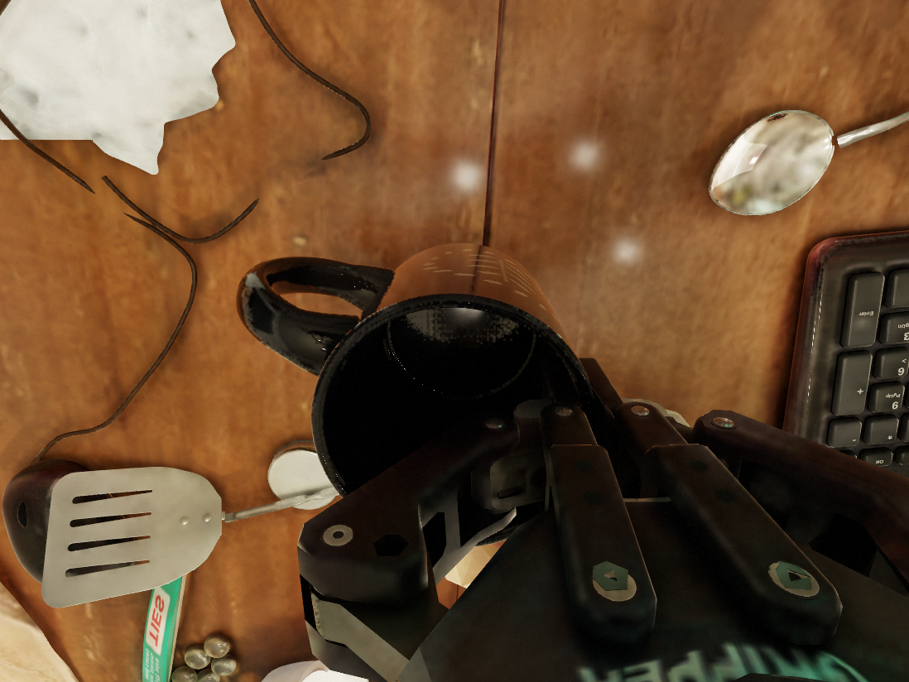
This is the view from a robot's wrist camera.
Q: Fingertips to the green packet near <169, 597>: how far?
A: 30.3 cm
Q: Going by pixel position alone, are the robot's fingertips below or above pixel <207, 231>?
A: Below
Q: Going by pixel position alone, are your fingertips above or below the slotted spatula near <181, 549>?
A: Above
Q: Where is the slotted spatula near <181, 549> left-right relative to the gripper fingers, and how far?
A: Left by 19.9 cm
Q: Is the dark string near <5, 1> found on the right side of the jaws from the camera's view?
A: No
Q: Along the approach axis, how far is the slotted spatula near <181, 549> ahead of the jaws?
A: 6.3 cm
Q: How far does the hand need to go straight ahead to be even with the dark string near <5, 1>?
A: 3.5 cm
